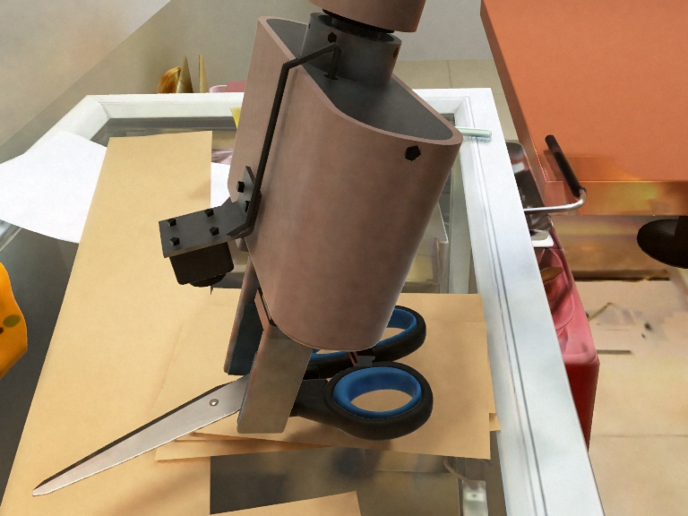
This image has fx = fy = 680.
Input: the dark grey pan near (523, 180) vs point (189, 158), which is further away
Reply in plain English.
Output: The dark grey pan near (523, 180), by depth.
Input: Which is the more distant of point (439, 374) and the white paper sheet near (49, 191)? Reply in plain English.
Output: The white paper sheet near (49, 191) is further.
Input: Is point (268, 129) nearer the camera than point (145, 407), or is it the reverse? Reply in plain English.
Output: Going with point (268, 129).
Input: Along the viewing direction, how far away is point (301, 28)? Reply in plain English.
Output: It's 30.7 cm away.
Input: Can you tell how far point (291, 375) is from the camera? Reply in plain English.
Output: Around 30.2 cm.
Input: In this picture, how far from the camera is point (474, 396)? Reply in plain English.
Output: Estimated at 38.0 cm.
